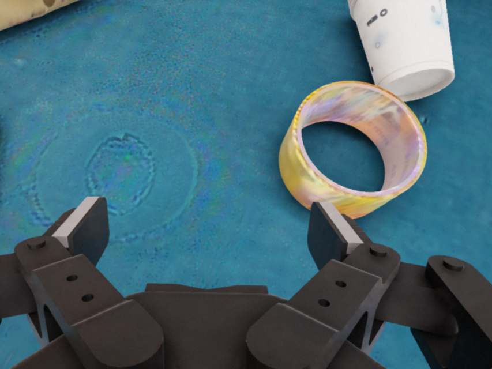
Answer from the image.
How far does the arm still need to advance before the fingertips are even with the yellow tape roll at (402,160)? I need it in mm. 105 mm.
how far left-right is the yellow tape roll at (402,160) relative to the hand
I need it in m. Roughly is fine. 0.14 m right.
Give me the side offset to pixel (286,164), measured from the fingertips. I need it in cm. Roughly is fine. 6 cm right.
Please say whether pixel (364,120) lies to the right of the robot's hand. Yes.
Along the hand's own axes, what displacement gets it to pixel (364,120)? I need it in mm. 121 mm right, 18 mm up, 139 mm forward.
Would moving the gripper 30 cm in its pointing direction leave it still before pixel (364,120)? No.
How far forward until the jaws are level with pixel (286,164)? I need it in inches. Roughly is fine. 4 in.
